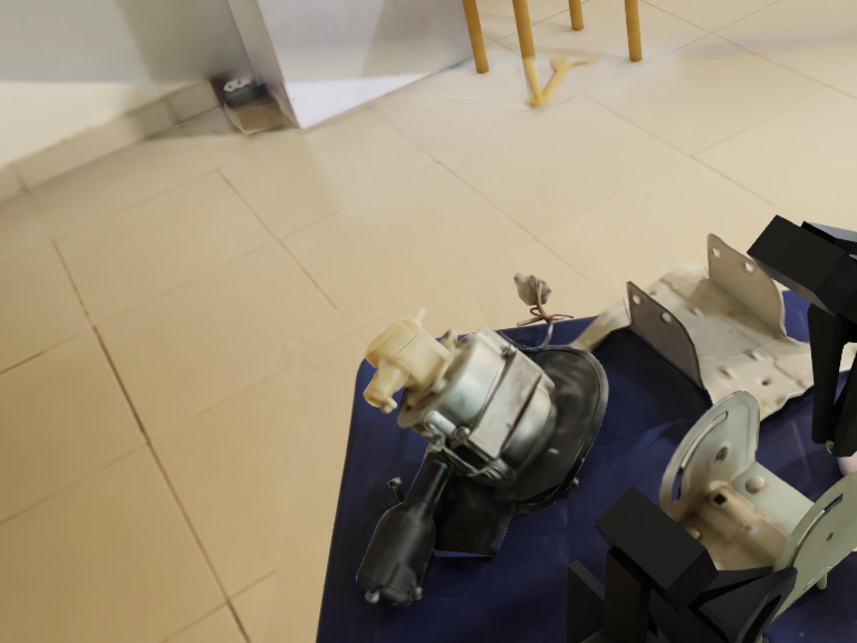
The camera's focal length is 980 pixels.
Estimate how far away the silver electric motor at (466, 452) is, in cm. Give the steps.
True span ≈ 14.3 cm
Edges: (393, 321), (508, 525)
Span in pixels = √((508 − 393)² + (525 − 321)²) = 234 px
Depth = focal length × true span / span in pixels = 980 × 14.3 / 234 = 59.9 cm
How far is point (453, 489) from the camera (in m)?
0.61
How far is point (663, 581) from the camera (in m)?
0.36
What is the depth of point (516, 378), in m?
0.59
